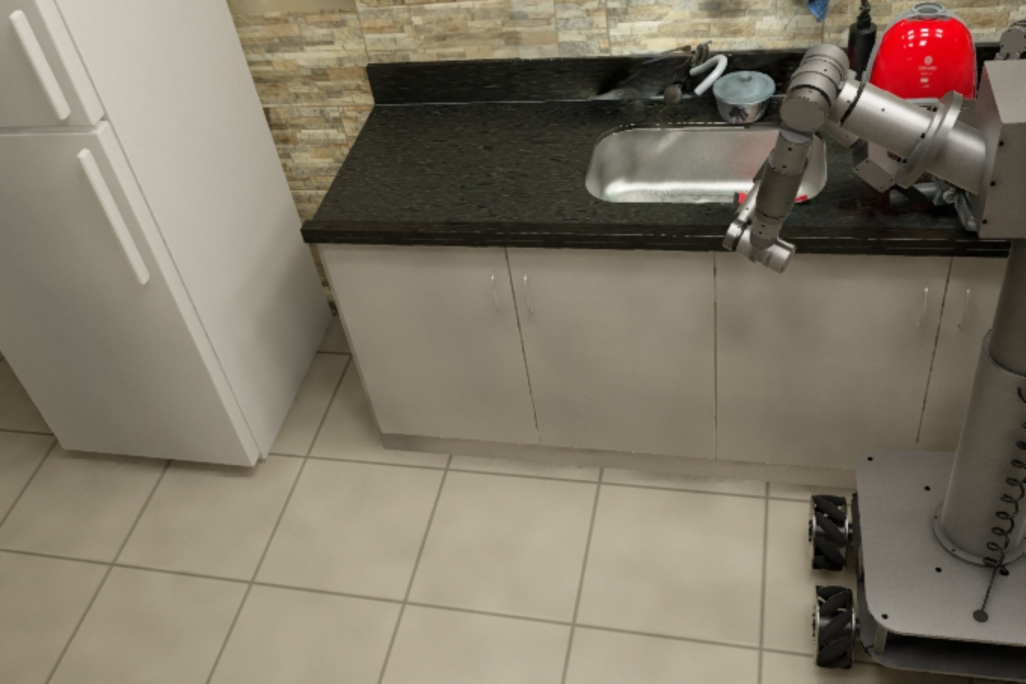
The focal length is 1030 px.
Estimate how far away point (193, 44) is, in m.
2.680
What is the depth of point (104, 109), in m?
2.347
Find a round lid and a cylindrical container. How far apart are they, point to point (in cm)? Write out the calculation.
Round lid: pixel (747, 88), depth ≈ 251.5 cm
Cylindrical container: pixel (741, 114), depth ≈ 253.5 cm
Difference across the image ≈ 5.9 cm
Depth difference = 253.5 - 251.5 = 2.0 cm
Total distance = √(difference across the image² + depth difference²) = √(5.9² + 2.0²) = 6.2 cm
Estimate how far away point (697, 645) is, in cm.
249.3
